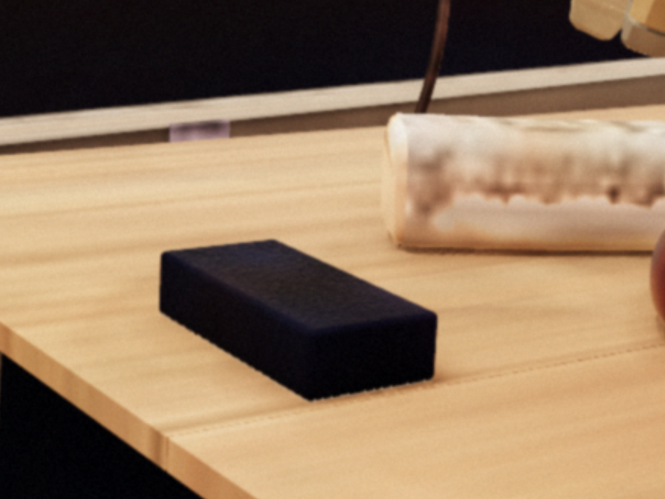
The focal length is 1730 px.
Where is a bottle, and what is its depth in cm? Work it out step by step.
Location: (472, 193)
Edge pixels: (560, 249), (564, 119)
Apparent span = √((564 - 560)² + (249 - 119)²) = 130 px
Actual span ≈ 7.0 cm
Distance from the camera = focal length × actual span / apparent span = 1730 × 7.0 / 130 = 93.2 cm
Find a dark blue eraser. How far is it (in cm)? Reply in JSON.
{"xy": [242, 305], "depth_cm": 68.4}
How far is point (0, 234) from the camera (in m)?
0.86
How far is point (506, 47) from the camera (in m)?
1.65
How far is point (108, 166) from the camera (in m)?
1.03
